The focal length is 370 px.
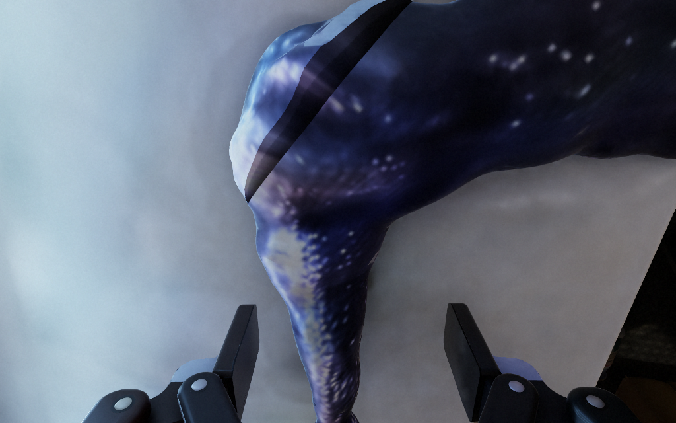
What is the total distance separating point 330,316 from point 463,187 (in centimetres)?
8.2

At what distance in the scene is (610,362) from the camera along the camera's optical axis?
98.0 centimetres

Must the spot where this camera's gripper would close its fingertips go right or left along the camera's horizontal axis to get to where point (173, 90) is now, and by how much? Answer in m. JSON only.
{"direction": "left", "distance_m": 0.081}

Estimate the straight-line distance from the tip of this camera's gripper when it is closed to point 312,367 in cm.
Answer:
3.0

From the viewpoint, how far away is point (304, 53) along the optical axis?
11.6cm

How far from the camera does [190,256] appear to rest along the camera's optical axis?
20.1 centimetres

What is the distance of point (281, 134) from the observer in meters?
0.13

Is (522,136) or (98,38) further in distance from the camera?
(98,38)

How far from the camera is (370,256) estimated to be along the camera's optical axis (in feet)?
0.52

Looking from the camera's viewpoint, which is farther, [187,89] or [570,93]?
[187,89]

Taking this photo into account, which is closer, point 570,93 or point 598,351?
point 570,93

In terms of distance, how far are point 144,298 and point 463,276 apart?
0.18 metres

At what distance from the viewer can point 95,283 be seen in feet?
0.71

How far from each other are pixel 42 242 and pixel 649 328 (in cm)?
133.1

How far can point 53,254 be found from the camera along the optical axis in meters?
0.21

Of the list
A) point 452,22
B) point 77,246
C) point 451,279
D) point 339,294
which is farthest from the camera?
point 77,246

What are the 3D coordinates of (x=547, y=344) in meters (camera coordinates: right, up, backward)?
(0.107, -0.068, -0.190)

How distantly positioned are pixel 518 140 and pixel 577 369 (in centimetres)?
14.6

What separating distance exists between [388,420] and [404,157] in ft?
0.58

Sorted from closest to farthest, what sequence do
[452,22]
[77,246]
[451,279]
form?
[452,22]
[451,279]
[77,246]

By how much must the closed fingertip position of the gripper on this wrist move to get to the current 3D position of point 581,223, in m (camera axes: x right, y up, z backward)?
(0.104, 0.037, -0.008)

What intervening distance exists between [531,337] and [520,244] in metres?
0.05

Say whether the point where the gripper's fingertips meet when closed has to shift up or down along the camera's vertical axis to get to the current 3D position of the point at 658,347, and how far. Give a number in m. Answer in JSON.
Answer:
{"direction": "down", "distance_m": 0.336}

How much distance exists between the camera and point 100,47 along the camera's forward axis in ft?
0.55

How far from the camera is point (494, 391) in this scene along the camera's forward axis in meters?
0.10

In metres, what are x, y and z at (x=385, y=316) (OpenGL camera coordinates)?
(0.026, -0.056, -0.197)

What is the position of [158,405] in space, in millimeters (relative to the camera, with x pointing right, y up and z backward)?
(-50, -54, -104)
